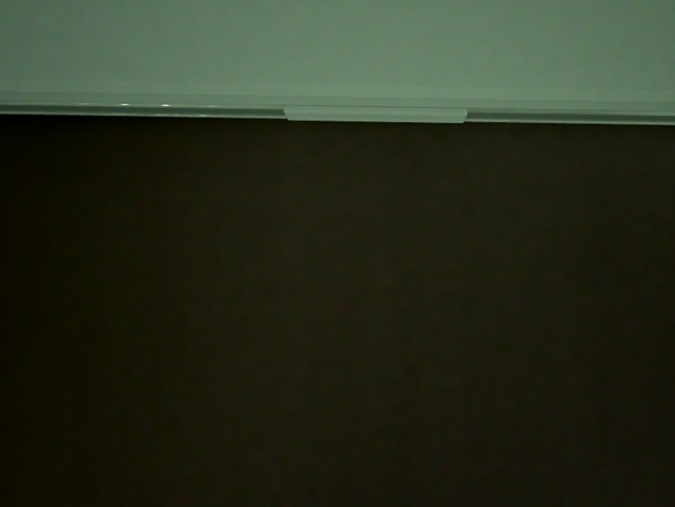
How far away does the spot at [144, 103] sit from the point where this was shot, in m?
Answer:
0.203 m
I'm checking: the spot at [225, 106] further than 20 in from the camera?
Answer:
no
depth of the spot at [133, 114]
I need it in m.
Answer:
0.223 m
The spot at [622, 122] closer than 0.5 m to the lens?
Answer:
yes
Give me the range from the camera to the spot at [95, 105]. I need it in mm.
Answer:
203 mm
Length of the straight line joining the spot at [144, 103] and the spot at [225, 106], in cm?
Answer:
1.7 cm
